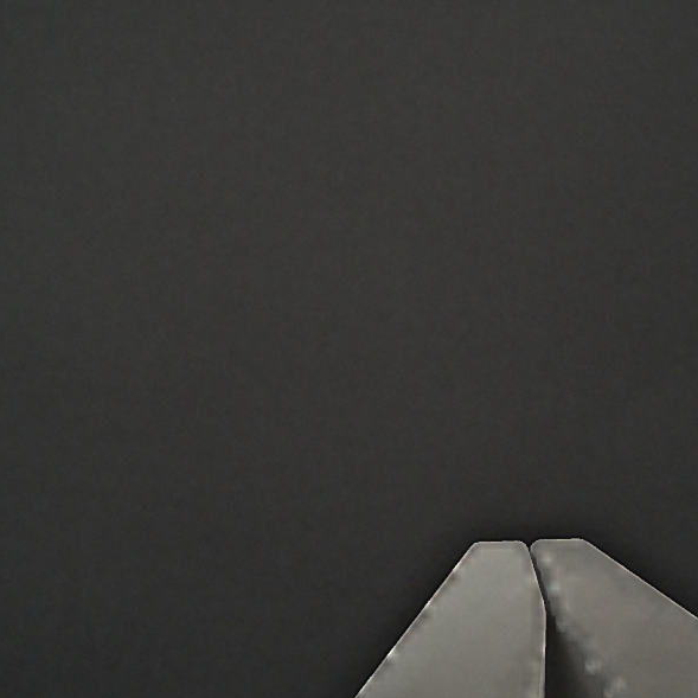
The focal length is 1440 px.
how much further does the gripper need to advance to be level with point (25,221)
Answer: 1.4 cm
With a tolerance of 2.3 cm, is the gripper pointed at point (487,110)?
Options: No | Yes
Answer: No
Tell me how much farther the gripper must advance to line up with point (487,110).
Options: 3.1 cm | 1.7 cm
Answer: 1.7 cm
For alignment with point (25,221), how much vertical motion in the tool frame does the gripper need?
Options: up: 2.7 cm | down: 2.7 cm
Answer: up: 2.7 cm
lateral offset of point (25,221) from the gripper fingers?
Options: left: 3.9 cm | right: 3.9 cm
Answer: left: 3.9 cm
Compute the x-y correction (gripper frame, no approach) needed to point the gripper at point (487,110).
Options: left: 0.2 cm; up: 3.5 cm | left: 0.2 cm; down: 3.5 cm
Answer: left: 0.2 cm; up: 3.5 cm
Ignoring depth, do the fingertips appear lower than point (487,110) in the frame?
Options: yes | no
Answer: yes
